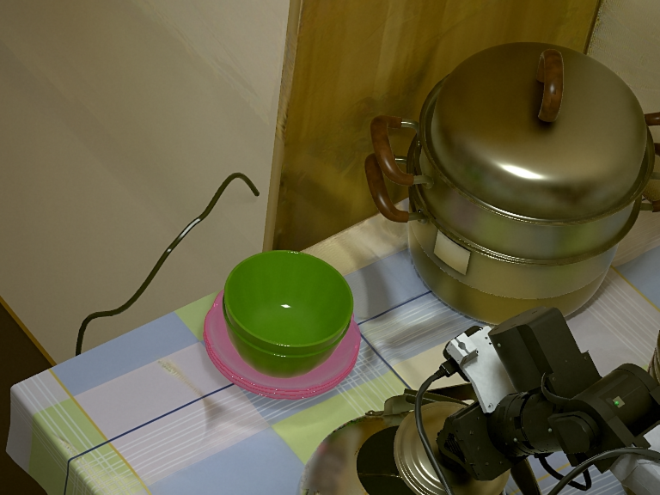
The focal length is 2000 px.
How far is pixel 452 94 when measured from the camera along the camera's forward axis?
2.31 m

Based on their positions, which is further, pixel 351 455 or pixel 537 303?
pixel 537 303

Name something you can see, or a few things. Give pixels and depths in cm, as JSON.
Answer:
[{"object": "steel steamer pot", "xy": [547, 286], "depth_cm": 236.2}, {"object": "green bowl", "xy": [260, 357], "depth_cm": 226.0}, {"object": "steel steamer tier", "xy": [584, 236], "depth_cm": 230.3}, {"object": "pink plate", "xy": [312, 390], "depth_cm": 228.1}]

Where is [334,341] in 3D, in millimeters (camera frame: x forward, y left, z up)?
(2275, -5, -107)

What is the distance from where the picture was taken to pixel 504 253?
231.5 centimetres

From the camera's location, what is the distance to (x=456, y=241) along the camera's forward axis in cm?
232.5

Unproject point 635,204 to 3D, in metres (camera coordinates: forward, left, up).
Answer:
(2.395, -0.366, 0.051)

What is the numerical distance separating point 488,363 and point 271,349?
44.7 centimetres

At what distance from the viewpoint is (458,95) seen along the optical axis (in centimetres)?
230.5

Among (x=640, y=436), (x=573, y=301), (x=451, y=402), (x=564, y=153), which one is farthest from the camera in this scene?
(x=573, y=301)

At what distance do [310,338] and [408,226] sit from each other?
0.22 meters

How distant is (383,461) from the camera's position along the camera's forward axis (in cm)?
220.6

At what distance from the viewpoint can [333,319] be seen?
233.5 centimetres

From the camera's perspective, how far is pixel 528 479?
79.96 inches

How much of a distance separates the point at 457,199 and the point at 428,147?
77mm

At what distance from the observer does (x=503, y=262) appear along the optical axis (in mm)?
2330

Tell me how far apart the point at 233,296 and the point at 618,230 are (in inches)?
18.10

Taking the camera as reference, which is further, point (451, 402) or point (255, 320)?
point (255, 320)
